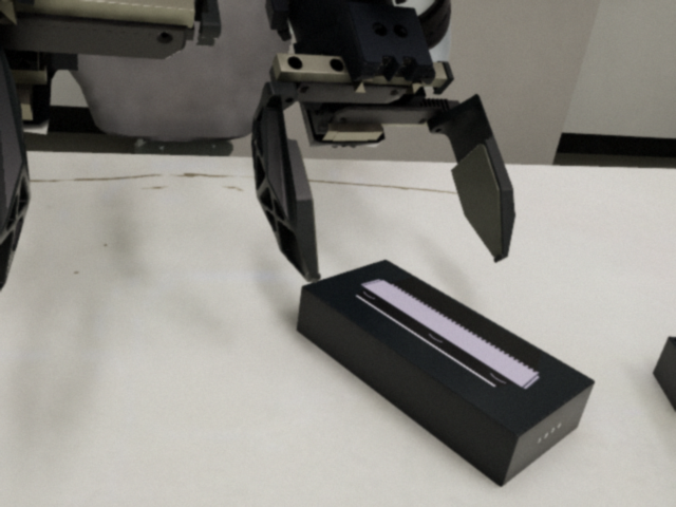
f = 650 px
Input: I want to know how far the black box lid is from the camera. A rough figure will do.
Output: From where the picture was taken, the black box lid is about 23 centimetres away.
